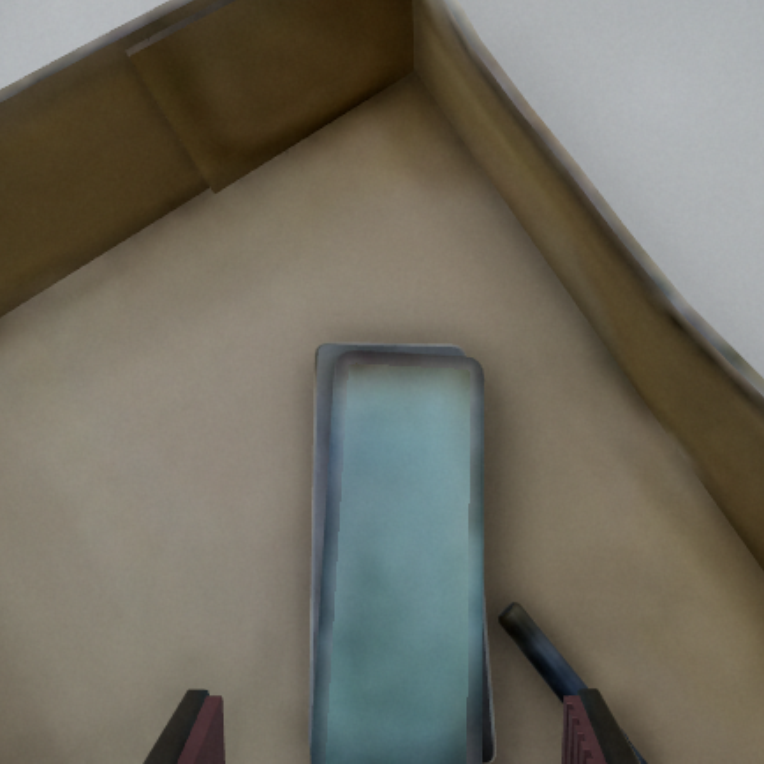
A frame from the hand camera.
To aim at the spot at column 750, row 493, must I shift up or down in what my camera sees?
=> up
fingertips—the thin dark pen near column 546, row 668 distance? Round it.
=> 0.06 m
How far in the gripper's pointing direction does the green whiteboard eraser lie beyond the fingertips? Round it.
=> 0.03 m
